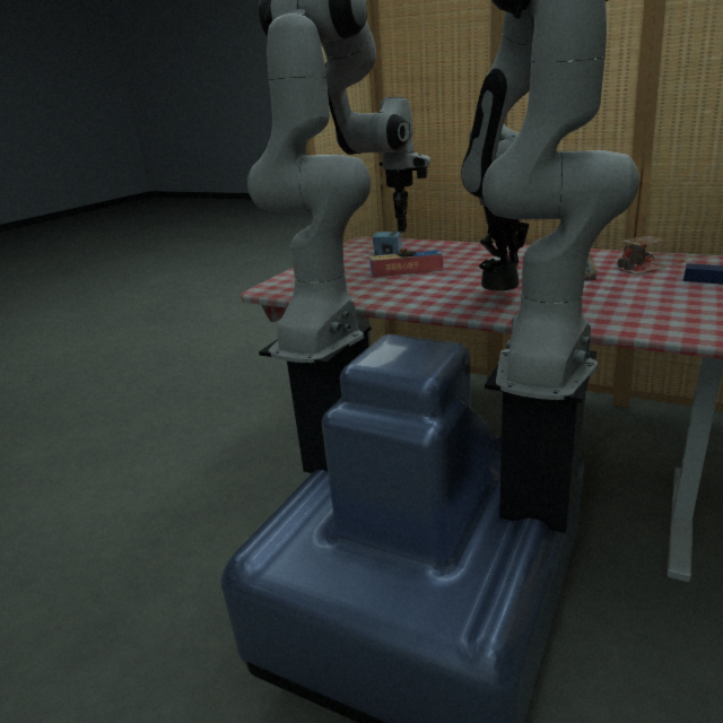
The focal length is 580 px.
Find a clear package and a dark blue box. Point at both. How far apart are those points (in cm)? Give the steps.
Clear package: pixel (633, 255), depth ≈ 159.9 cm
Dark blue box: pixel (691, 275), depth ≈ 150.7 cm
Difference in the image plane ≈ 13.2 cm
Depth difference = 159.9 - 150.7 = 9.2 cm
Total distance = √(difference in the image plane² + depth difference²) = √(13.2² + 9.2²) = 16.1 cm
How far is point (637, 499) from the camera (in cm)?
183.9
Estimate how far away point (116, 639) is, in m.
1.474
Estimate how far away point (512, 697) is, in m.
0.959
